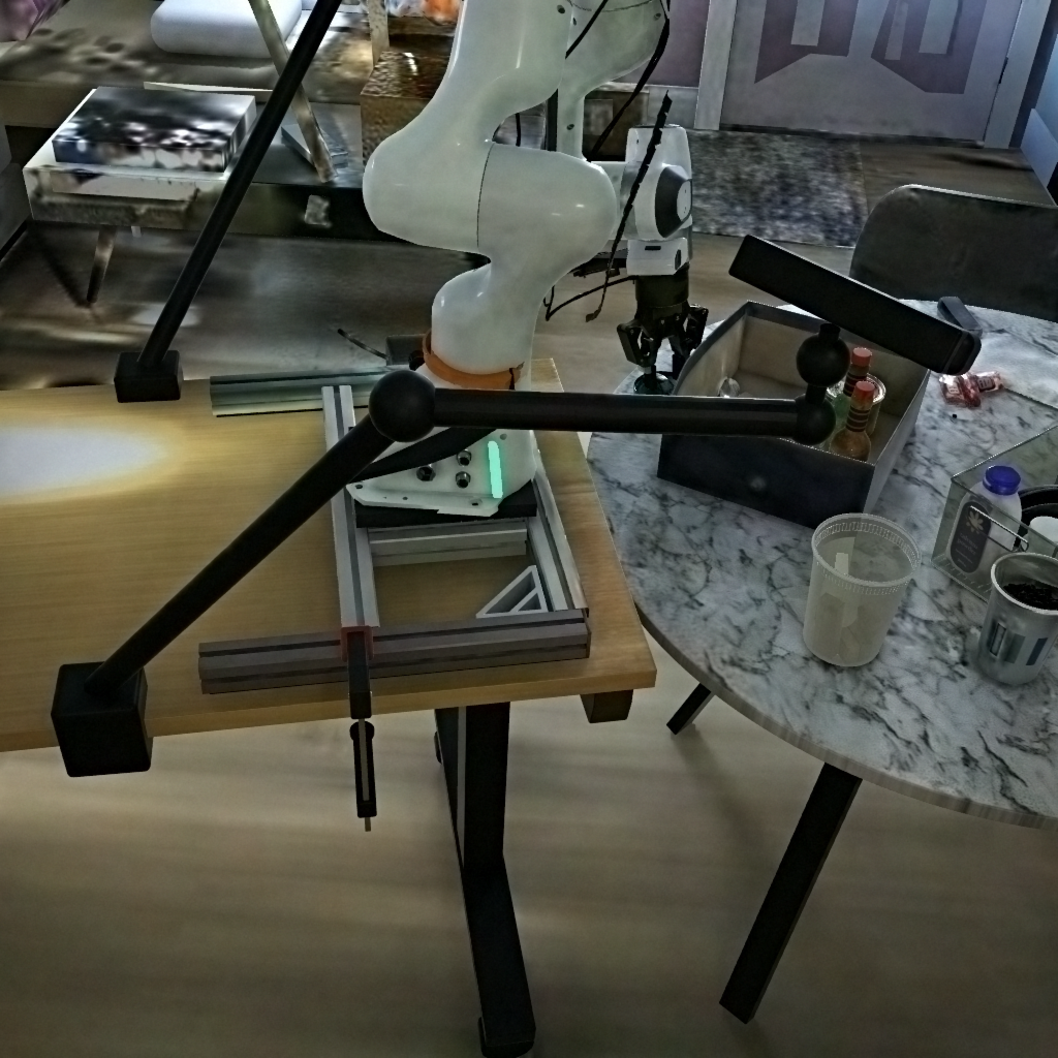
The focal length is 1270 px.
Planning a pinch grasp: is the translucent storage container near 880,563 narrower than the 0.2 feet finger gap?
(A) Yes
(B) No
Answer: B
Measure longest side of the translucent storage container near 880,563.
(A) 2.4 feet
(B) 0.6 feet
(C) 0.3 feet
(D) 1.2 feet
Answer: B
